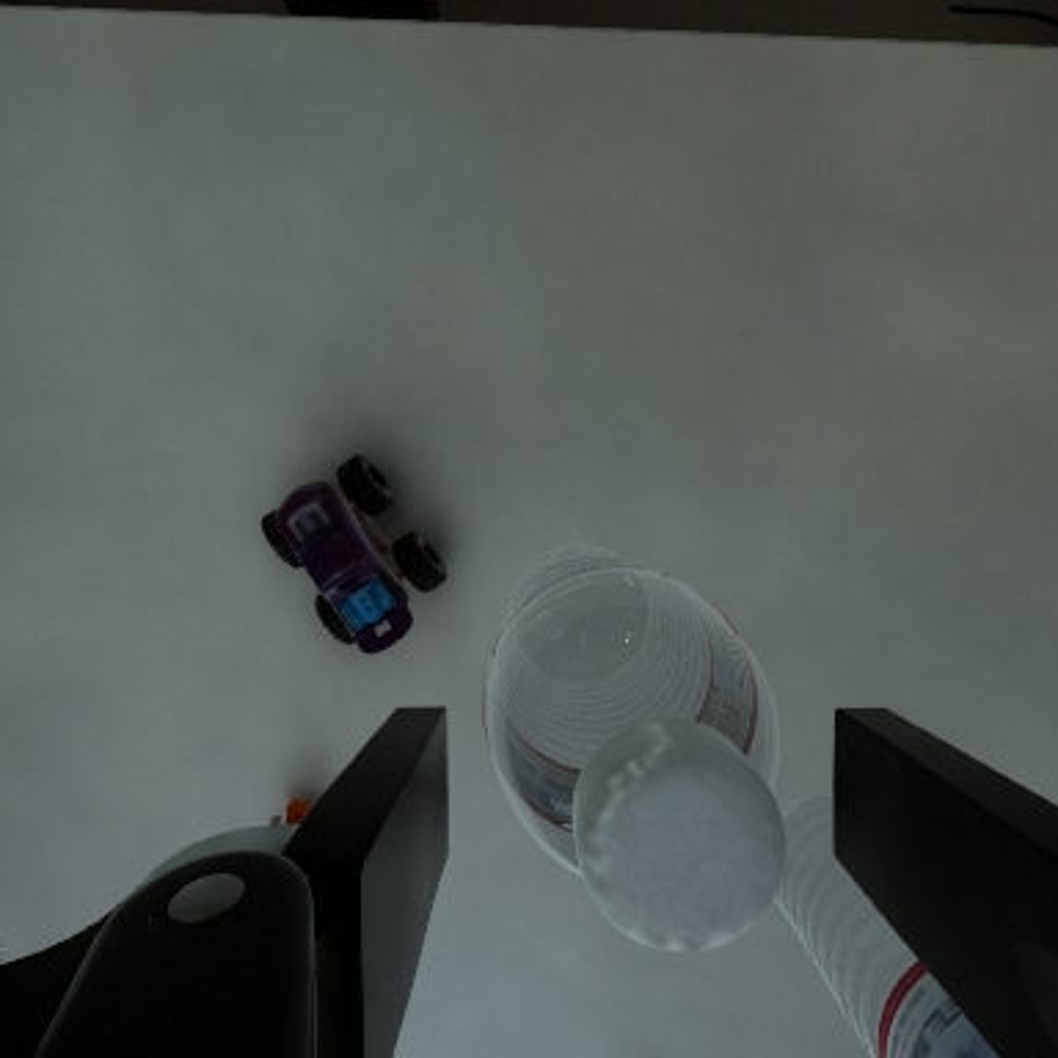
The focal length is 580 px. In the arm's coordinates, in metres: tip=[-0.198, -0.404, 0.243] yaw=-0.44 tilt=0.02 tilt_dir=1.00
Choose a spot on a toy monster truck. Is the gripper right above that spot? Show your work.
Toy monster truck: at (309, 533)
Going straight down, the gripper lands at: (572, 597)
Offset right in the image ≈ -0.104 m
Offset up in the image ≈ 0.031 m
Image right, in the arm's axes = (cos(yaw), sin(yaw)) = (cos(-0.44), sin(-0.44)) = (0.905, -0.426)
Image up, in the arm's axes = (-sin(yaw), cos(yaw)) = (0.426, 0.905)
Move = offset right * image right + offset up * image up = -0.104 * (0.905, -0.426) + 0.031 * (0.426, 0.905) = (-0.081, 0.072) m
Target = tip + move = (-0.198, -0.404) + (-0.081, 0.072) = (-0.279, -0.332) m
Distance to move = sqrt((-0.081)^2 + 0.072^2) = 0.108 m
Lined up (within 0.02 m)? 0.108 >= 0.02, so no
